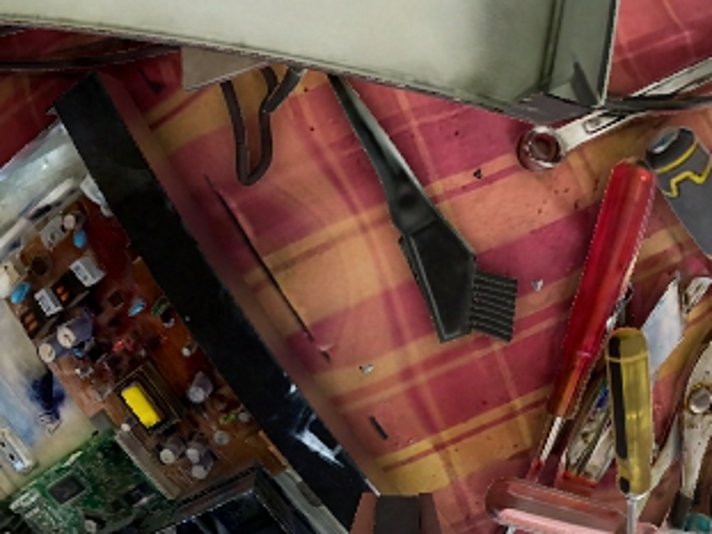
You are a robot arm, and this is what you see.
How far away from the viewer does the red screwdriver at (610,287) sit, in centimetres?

~23.9 cm

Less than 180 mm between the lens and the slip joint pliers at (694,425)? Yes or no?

no

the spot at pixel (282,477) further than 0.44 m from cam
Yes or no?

no

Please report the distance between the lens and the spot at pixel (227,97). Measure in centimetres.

~22.6 cm

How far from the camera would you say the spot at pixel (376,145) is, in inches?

~9.6 in

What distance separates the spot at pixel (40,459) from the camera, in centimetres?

~26.6 cm

